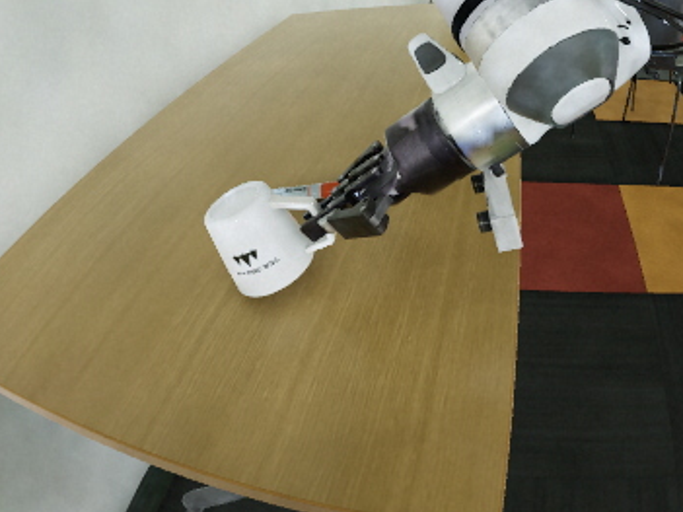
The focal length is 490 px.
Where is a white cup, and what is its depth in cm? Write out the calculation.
Pixel: (257, 263)
Edge pixels: (223, 258), (319, 202)
Apparent size = √((319 - 223)² + (258 - 202)²) = 111 px
Physical size ≈ 11.1 cm
Depth = focal length × physical size / apparent size = 490 × 11.1 / 111 = 49.0 cm
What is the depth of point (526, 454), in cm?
101.4
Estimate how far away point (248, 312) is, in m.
0.484
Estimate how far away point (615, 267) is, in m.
1.477
